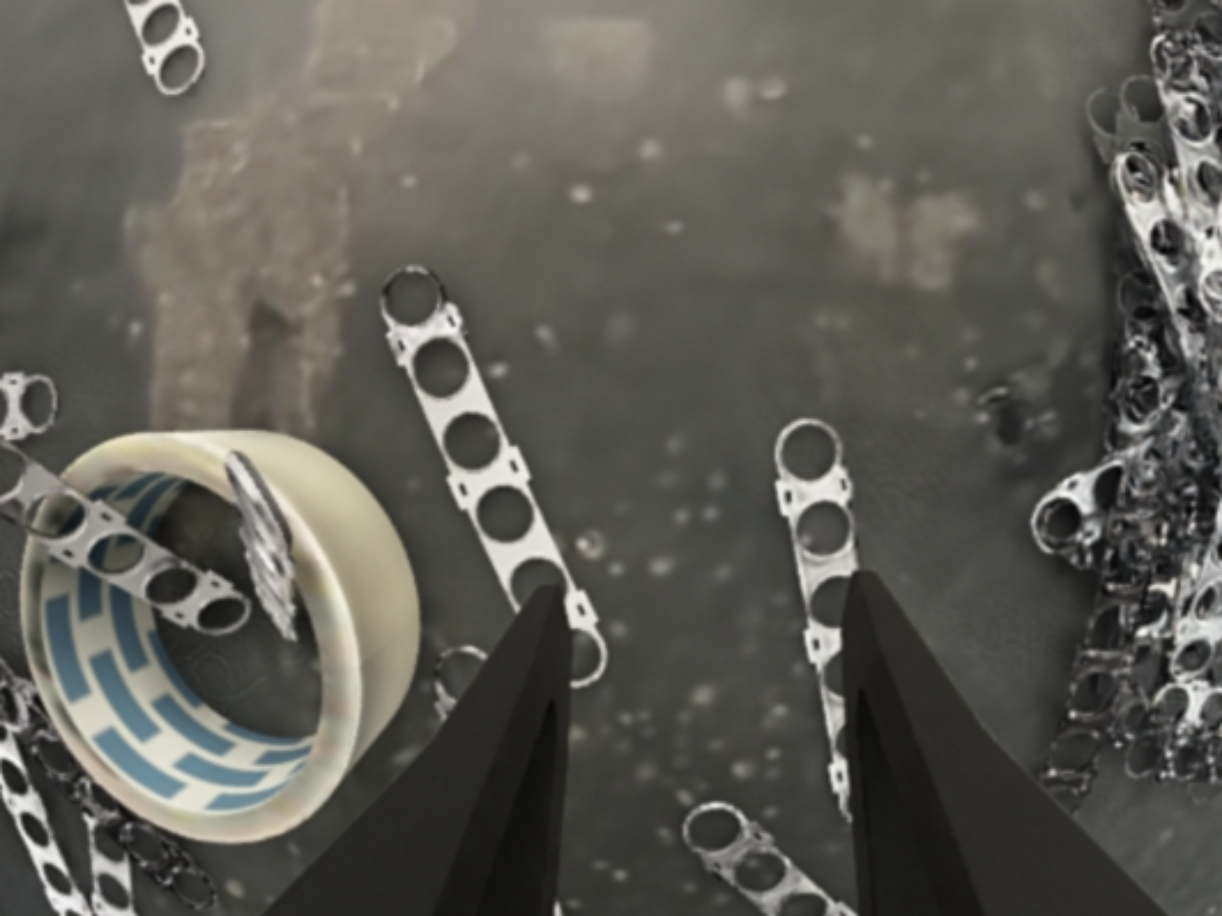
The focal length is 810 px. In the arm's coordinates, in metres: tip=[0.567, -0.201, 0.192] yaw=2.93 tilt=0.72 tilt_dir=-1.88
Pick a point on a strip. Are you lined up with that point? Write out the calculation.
Strip: at (804, 495)
Spot straight below the gripper: (673, 520)
Error right in the image ≈ 0.033 m
Error up in the image ≈ 0.007 m
Image right, in the arm's axes = (cos(yaw), sin(yaw)) = (cos(2.93), sin(2.93)) = (-0.978, 0.210)
Image up, in the arm's axes = (-sin(yaw), cos(yaw)) = (-0.210, -0.978)
Move = error right × image right + error up × image up = 0.033 × (-0.978, 0.210) + 0.007 × (-0.210, -0.978) = (-0.034, 0.000) m
Goal = tip + move = (0.567, -0.201) + (-0.034, 0.000) = (0.533, -0.201) m
Length of the move = √((-0.034)² + 0.000²) = 0.034 m
Lined up (within 0.02 m)? 0.034 ≥ 0.02, so no
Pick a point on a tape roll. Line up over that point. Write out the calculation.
Tape roll: at (113, 663)
Spot straight below the gripper: (673, 520)
Error right in the image ≈ -0.148 m
Error up in the image ≈ -0.038 m
Image right, in the arm's axes = (cos(yaw), sin(yaw)) = (cos(2.93), sin(2.93)) = (-0.978, 0.210)
Image up, in the arm's axes = (-sin(yaw), cos(yaw)) = (-0.210, -0.978)
Move = error right × image right + error up × image up = -0.148 × (-0.978, 0.210) + (-0.038) × (-0.210, -0.978) = (0.153, 0.006) m
Goal = tip + move = (0.567, -0.201) + (0.153, 0.006) = (0.720, -0.195) m
Length of the move = √(0.153² + 0.006²) = 0.153 m
Already lined up (within 0.02 m)? 0.153 ≥ 0.02, so no
